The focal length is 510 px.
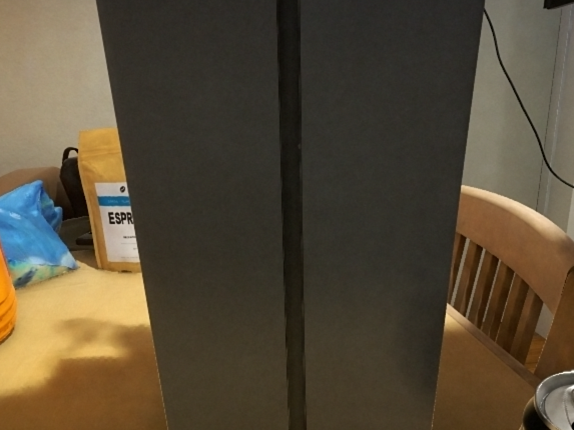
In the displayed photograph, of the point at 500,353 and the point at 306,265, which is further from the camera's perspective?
the point at 500,353

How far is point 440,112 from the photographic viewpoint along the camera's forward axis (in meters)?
0.297

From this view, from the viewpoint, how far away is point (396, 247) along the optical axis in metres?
0.318

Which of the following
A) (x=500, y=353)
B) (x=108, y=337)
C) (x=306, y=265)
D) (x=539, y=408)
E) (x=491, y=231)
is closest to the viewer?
(x=539, y=408)

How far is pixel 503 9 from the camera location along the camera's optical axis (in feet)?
6.341

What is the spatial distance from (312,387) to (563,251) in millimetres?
327

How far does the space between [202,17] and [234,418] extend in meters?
0.259

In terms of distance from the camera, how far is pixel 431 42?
28.6 centimetres

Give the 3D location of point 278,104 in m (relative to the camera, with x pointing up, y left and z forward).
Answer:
(0.062, 0.005, 0.290)

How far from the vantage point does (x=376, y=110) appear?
29.4cm

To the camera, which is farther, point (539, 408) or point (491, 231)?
point (491, 231)

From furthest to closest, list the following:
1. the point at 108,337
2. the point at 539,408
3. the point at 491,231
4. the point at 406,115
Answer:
1. the point at 491,231
2. the point at 108,337
3. the point at 406,115
4. the point at 539,408

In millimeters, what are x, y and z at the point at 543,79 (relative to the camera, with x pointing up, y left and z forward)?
(499, -944, 1986)

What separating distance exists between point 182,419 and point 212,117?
21.0cm

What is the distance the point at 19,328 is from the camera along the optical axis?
1.969 feet

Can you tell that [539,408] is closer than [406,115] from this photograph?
Yes

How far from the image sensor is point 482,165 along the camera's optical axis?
81.78 inches

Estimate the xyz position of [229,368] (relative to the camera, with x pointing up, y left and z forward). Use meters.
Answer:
(-0.104, 0.039, 0.337)

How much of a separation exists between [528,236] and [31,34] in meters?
1.462

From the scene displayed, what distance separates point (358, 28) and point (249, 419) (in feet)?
0.855

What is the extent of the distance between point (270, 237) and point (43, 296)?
519 mm

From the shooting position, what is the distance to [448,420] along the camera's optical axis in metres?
0.426

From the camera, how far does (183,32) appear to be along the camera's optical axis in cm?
27.7
